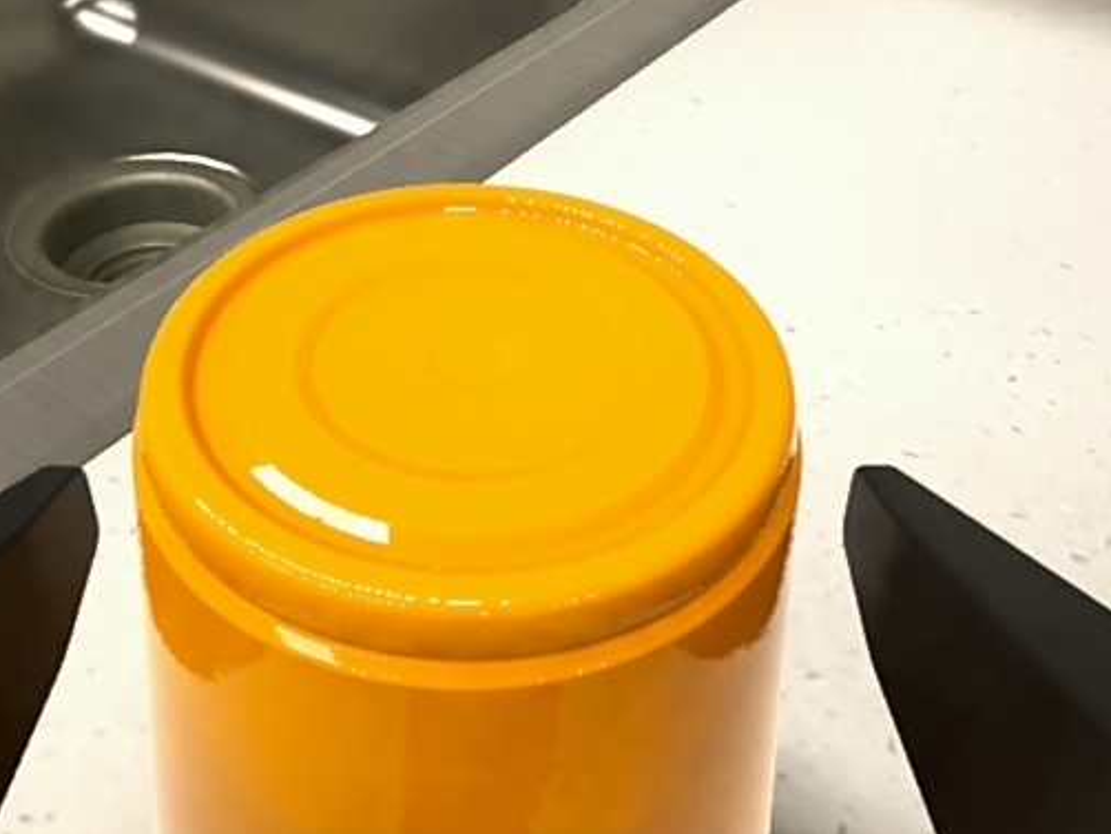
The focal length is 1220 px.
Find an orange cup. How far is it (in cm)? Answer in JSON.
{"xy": [366, 759], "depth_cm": 9.2}
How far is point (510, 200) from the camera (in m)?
0.13
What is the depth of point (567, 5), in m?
0.52
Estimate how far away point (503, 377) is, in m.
0.11
